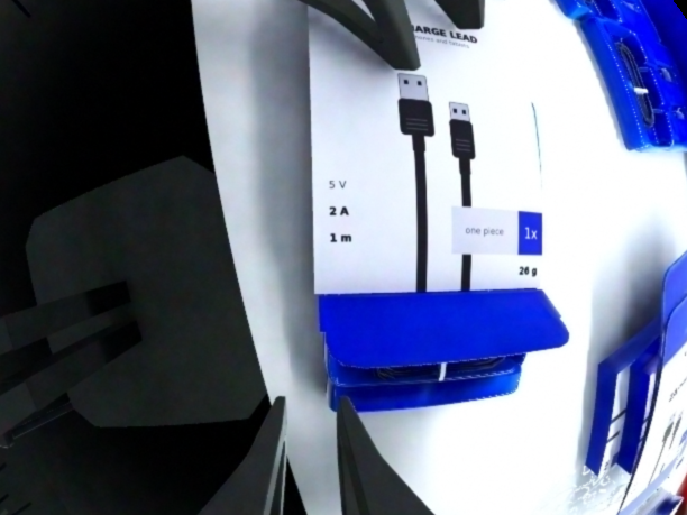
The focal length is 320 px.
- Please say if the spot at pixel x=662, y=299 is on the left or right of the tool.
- Pretty sure it's right.
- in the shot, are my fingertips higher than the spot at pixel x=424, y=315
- No.
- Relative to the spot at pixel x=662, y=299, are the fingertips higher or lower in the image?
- In the image, the fingertips appear lower than the spot at pixel x=662, y=299.
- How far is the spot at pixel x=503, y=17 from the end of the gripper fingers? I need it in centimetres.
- Close to 20.1 centimetres.
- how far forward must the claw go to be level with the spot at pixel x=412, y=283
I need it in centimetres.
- 2.9 centimetres.
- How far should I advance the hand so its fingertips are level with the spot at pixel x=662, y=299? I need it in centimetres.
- Something like 0.7 centimetres.
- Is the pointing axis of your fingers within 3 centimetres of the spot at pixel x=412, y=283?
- No
